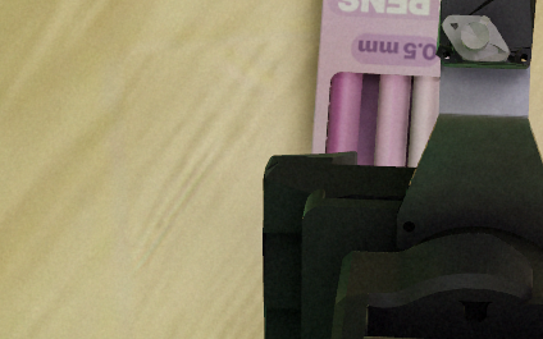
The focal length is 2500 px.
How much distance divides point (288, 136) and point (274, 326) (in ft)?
0.509

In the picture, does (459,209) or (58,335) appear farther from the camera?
(58,335)

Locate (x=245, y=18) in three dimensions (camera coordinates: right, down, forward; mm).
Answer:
(-10, -55, 918)

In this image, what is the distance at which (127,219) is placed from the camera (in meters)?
0.912

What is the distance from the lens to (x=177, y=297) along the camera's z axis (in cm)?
90.6

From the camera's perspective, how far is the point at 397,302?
67.4cm

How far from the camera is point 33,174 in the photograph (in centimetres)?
91.8

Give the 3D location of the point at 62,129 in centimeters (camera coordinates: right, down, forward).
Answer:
(-7.7, -1.5, 92.0)

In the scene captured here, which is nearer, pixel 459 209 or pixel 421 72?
pixel 459 209

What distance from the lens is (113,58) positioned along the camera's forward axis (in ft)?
3.023

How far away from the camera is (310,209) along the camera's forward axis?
71.9 cm

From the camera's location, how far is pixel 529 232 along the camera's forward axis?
71.2 cm

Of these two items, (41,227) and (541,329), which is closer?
(541,329)

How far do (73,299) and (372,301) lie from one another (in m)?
0.256

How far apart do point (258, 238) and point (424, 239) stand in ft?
0.639

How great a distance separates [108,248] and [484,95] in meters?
0.248

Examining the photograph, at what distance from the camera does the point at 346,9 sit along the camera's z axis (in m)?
0.897
